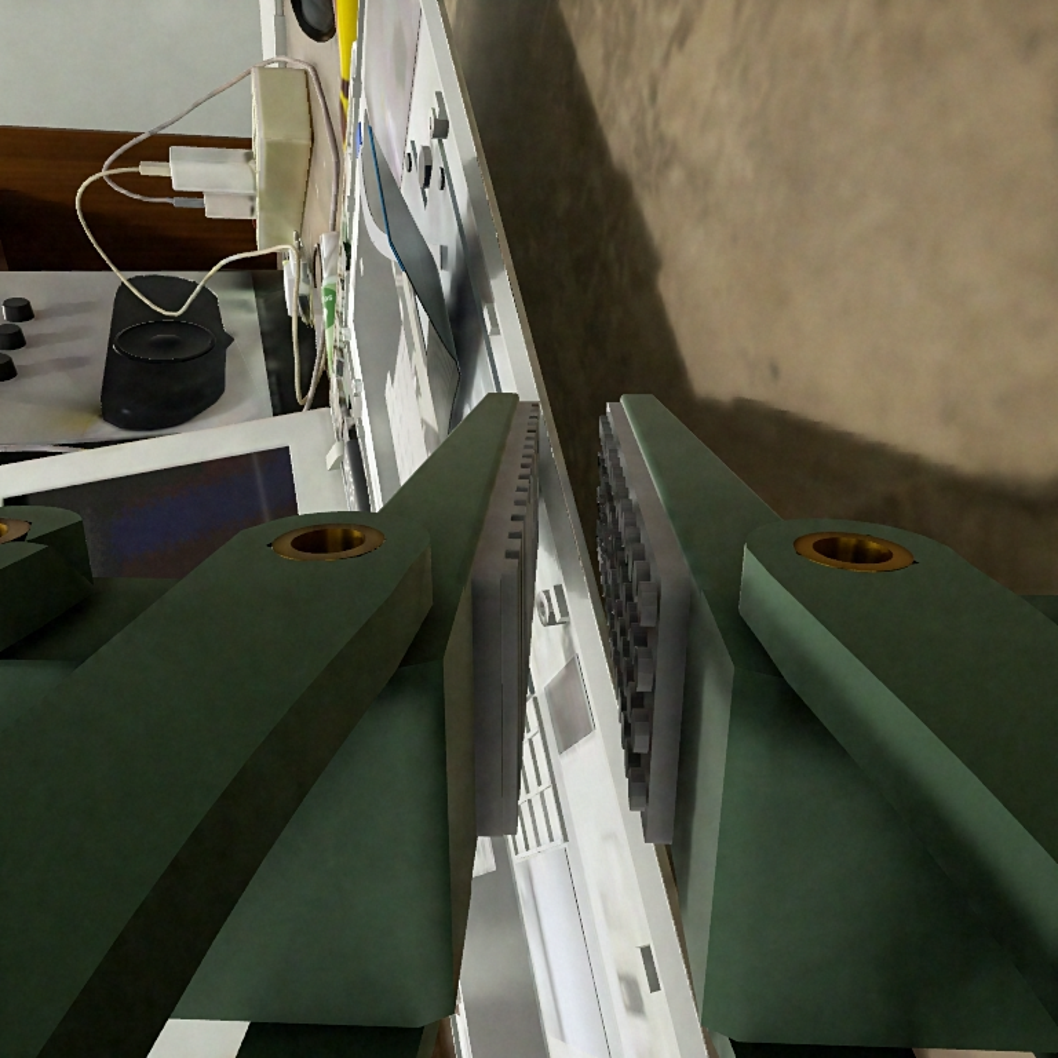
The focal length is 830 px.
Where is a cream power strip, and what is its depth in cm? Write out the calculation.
Position in the image: (291, 112)
Edge pixels: (255, 158), (310, 158)
Apparent size = 310 - 255 = 55 px
Actual size ≈ 4.1 cm
Distance = focal length * actual size / apparent size = 830 * 4.1 / 55 = 61.9 cm
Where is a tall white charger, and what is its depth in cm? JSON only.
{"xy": [222, 177], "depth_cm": 67.4}
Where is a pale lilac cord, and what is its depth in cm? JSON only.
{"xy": [320, 90], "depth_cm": 52.5}
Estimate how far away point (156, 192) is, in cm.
108.5
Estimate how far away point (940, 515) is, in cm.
9.1
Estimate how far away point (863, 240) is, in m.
0.098
